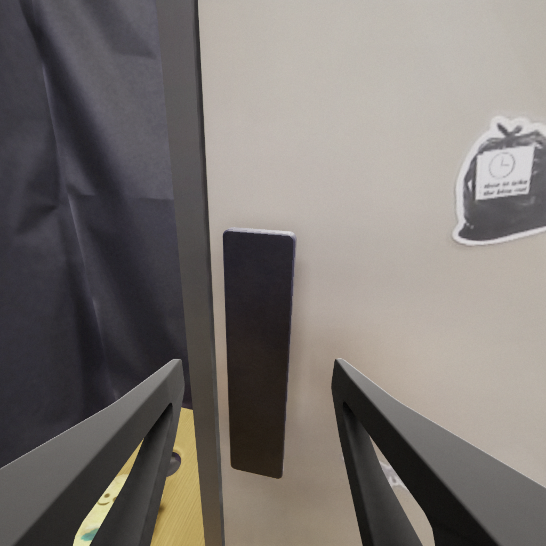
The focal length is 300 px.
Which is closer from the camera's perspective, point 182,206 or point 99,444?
point 99,444

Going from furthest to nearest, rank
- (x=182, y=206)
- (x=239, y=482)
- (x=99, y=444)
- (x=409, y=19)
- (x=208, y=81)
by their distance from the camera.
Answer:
(x=239, y=482) → (x=182, y=206) → (x=208, y=81) → (x=409, y=19) → (x=99, y=444)

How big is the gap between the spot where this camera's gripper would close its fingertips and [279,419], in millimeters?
55

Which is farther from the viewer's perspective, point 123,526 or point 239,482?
point 239,482

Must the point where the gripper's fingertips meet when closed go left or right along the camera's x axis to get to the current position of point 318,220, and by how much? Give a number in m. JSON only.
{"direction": "right", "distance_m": 0.027}

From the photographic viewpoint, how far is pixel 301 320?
0.550 feet

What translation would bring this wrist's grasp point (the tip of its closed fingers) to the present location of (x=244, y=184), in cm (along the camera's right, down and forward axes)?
(-0.9, -8.0, 3.7)

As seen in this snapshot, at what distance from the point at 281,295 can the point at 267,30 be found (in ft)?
0.36

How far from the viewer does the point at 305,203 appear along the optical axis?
0.14m

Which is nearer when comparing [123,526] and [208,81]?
[123,526]

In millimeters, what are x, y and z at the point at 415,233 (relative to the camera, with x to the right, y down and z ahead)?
(66, -19, 139)

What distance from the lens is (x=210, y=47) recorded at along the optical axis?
0.13 m

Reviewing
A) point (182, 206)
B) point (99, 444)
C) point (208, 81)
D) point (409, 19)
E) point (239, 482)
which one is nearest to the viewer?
point (99, 444)

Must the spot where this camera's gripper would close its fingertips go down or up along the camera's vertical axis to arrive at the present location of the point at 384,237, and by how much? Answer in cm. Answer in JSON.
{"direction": "up", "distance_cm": 5.4}

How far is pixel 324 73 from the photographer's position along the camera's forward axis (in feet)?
0.41

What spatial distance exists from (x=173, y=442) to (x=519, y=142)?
17.1cm

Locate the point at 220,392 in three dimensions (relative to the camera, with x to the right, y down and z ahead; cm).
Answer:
(-3.5, 8.0, 19.9)

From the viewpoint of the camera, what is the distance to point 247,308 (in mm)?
132

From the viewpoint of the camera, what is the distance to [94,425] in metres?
0.06

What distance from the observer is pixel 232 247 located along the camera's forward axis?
12.3cm

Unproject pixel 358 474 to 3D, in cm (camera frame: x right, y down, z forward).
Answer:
(2.5, 5.8, 8.6)

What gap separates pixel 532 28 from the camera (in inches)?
4.22

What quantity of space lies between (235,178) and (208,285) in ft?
0.20

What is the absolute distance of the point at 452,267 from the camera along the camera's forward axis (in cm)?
14.1

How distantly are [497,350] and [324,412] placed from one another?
0.10 m

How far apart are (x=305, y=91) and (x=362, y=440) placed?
0.445 ft

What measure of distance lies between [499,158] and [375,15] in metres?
0.07
